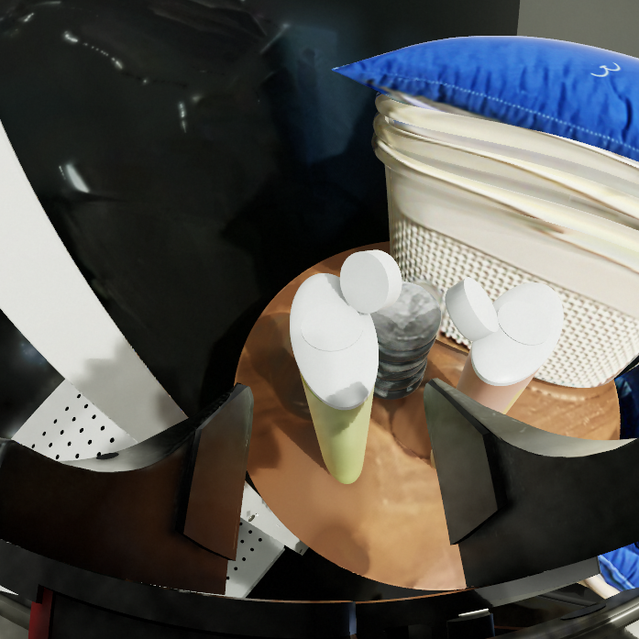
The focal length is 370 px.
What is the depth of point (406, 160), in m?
0.29
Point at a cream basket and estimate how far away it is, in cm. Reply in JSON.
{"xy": [547, 188], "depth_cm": 22.9}
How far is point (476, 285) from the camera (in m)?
0.22
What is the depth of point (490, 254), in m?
0.30
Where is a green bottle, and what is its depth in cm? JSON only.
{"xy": [349, 342], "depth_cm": 21.4}
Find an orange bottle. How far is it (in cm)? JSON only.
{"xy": [503, 347], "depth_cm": 20.5}
